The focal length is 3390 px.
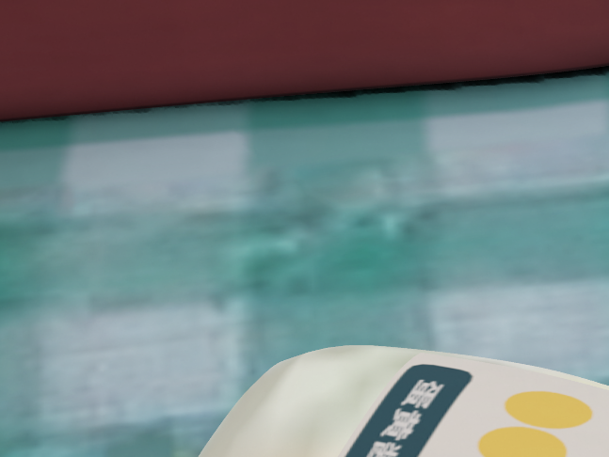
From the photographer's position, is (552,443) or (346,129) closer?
(552,443)

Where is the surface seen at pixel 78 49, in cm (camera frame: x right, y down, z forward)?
(-4.5, -3.5, 67.0)

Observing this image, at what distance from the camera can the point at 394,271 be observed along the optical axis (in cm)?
62.3

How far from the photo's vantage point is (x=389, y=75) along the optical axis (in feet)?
2.200

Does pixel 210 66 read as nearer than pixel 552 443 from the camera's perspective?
No

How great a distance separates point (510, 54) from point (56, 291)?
10.4 centimetres

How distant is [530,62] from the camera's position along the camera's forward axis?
0.667 metres

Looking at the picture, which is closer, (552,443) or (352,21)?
(552,443)

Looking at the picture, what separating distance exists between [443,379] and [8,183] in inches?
6.14

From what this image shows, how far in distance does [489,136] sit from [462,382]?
134 mm

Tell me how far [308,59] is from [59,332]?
84mm

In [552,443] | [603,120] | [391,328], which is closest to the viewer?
[552,443]

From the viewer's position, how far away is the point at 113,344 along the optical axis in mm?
618

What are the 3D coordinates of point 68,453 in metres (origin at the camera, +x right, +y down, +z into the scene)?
(-0.042, 0.040, 0.596)

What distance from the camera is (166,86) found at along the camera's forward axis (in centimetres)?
67.4

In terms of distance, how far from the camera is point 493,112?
66.3cm

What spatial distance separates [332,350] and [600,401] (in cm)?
4.7

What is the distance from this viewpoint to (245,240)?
637 millimetres

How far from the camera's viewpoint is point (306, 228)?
638 millimetres

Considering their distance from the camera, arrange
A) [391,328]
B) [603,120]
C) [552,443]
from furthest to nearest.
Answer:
[603,120] → [391,328] → [552,443]

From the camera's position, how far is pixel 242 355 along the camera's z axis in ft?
2.002

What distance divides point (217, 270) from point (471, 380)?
11.0cm

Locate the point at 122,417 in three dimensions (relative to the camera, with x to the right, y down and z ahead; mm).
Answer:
(-32, 34, 602)
